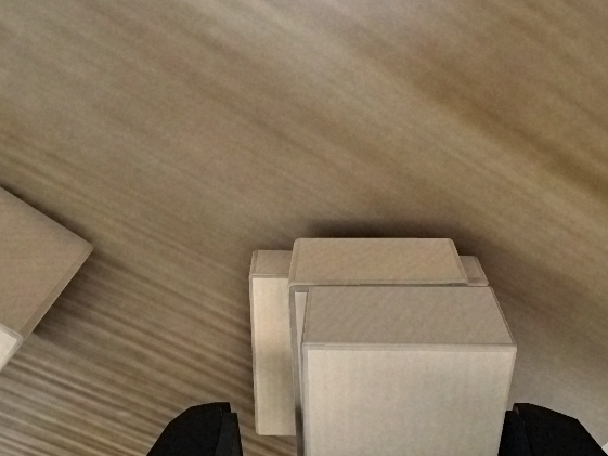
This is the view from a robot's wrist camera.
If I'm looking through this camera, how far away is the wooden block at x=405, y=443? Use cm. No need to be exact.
8 centimeters
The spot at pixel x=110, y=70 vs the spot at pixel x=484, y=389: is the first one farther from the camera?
Yes
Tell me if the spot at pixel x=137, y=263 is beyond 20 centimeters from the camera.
No
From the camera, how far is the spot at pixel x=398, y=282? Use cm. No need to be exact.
9 centimeters
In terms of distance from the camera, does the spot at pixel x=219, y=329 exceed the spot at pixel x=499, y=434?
Yes
